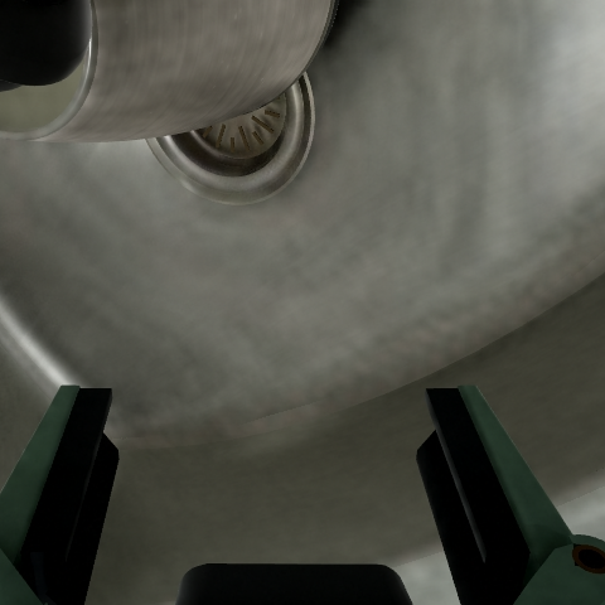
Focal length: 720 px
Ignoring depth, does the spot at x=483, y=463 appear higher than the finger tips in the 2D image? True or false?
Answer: False
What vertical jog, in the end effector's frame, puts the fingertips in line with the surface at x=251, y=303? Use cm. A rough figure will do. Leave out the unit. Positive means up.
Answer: -13
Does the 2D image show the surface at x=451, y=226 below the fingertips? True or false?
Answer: False
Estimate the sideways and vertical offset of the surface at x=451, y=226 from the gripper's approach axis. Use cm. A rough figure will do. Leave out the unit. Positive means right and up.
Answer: (+11, -5)
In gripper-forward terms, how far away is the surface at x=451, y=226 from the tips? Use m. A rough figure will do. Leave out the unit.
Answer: 0.23
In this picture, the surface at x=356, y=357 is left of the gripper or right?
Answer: right
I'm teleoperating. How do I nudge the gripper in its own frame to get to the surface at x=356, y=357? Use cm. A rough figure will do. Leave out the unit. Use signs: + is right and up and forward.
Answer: (+6, -15, +25)
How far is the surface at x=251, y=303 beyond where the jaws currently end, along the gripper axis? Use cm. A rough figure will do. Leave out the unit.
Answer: 29
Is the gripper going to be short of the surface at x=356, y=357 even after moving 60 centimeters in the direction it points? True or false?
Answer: False
